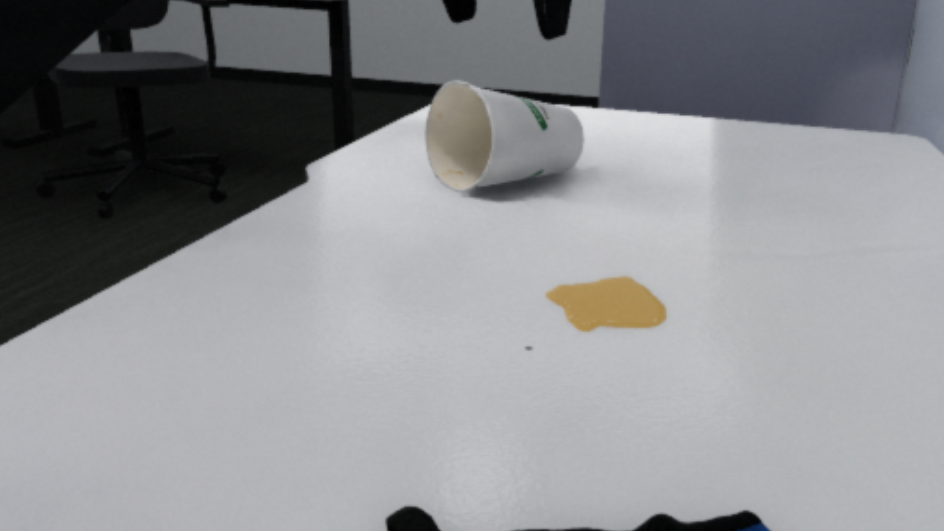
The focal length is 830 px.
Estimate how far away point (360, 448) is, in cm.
32.9
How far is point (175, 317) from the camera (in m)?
0.429
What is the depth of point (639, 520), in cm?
29.6
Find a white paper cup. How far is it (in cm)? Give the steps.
Position in the image: (462, 161)
Edge pixels: (426, 128), (575, 165)
Size in the image = √((575 − 426)² + (165 − 128)²) = 154 px
Actual size ≈ 13.2 cm
Depth = focal length × actual size ÷ size in the image = 830 × 13.2 ÷ 154 = 71.1 cm
